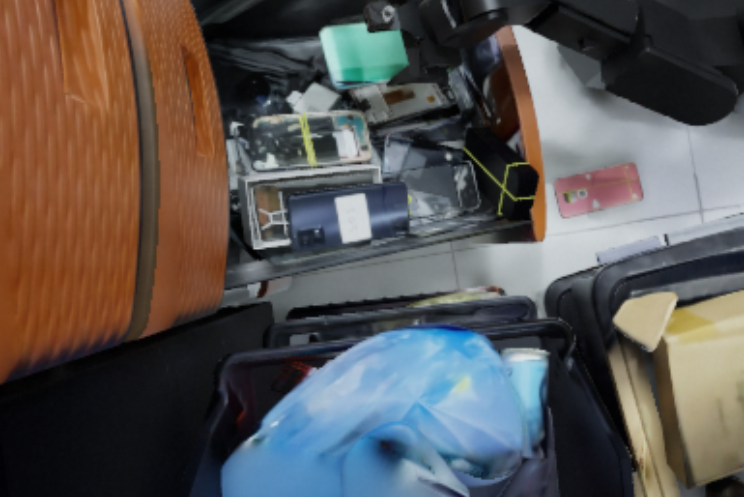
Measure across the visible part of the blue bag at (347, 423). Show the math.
Real size ~ 26.8 cm
Endpoints: (237, 445), (513, 392)
Apparent size = sqrt((513 - 237)**2 + (445 - 392)**2) = 281 px
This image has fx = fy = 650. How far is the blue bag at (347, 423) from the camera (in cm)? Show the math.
Depth = focal length * real size / apparent size = 650 * 26.8 / 281 = 62.0 cm
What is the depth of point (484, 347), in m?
0.68
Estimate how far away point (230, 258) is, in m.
0.95
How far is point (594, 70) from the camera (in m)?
1.15
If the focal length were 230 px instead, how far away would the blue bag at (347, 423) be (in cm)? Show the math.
Depth = focal length * real size / apparent size = 230 * 26.8 / 281 = 21.9 cm
